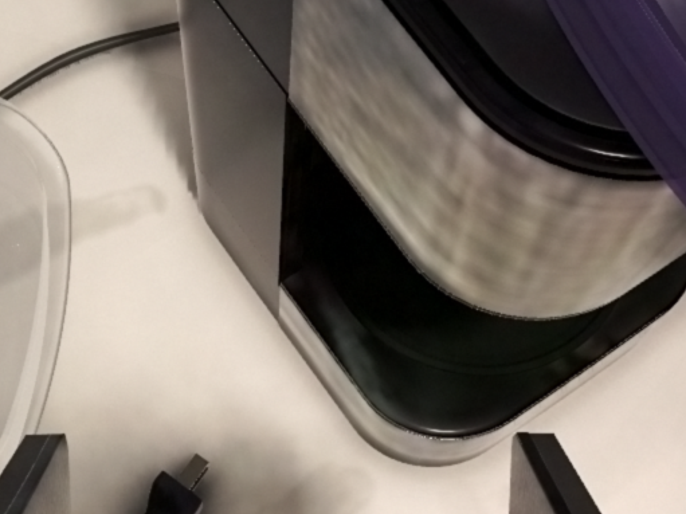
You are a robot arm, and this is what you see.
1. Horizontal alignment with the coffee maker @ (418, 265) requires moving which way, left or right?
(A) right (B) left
A
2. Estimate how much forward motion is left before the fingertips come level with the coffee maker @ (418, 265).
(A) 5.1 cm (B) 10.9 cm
B
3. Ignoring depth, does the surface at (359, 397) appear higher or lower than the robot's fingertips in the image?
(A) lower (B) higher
B
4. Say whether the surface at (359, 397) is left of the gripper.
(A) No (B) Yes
A
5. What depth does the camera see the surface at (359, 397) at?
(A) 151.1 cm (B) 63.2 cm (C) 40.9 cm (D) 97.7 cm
C
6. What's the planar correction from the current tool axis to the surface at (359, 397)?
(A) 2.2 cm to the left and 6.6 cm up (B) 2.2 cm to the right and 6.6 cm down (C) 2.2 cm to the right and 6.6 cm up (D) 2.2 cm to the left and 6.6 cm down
B
